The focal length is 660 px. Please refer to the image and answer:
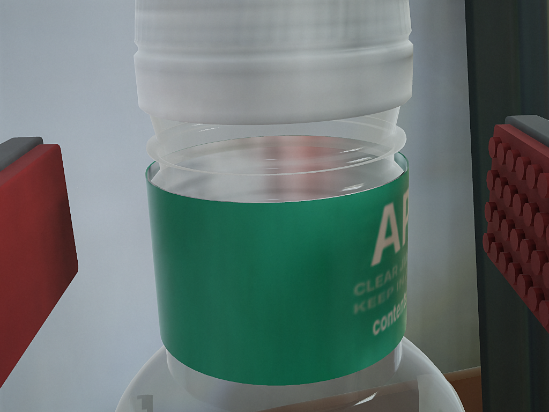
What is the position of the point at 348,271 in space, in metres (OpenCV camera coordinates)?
(0.010, 0.009, 0.090)

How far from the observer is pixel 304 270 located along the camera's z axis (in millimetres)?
88

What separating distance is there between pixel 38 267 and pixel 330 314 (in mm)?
40

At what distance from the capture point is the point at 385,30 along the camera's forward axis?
3.34 inches

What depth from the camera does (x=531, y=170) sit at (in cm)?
8.4

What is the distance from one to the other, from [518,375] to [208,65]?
0.750 feet

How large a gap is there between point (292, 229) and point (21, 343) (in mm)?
37

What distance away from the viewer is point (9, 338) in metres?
0.079

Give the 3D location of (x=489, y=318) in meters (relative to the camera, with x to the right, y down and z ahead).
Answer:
(0.091, 0.048, 0.281)

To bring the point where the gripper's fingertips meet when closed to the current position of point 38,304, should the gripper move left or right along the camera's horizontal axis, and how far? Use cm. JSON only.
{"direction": "left", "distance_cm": 3.2}

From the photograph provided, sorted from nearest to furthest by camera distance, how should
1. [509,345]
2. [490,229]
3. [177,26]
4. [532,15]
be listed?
[177,26] → [490,229] → [532,15] → [509,345]

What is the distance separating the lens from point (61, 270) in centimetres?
9.9

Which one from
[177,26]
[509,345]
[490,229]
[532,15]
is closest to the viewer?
[177,26]

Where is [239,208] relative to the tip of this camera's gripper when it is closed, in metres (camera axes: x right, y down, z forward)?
(-0.005, 0.003, -0.023)

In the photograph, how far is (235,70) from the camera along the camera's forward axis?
0.080m

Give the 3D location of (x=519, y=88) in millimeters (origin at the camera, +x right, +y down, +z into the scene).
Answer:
(91, -44, 245)

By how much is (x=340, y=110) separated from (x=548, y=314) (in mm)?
36

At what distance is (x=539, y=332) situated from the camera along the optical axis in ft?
0.858

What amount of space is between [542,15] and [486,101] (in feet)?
0.123

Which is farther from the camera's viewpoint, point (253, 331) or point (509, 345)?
point (509, 345)

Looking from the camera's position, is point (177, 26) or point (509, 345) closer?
point (177, 26)

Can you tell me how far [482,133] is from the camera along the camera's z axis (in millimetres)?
269

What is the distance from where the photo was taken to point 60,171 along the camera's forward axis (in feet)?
0.330

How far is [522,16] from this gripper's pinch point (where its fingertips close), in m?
0.175

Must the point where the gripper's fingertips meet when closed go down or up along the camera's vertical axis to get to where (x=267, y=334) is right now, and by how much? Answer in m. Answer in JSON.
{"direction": "down", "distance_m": 0.020}
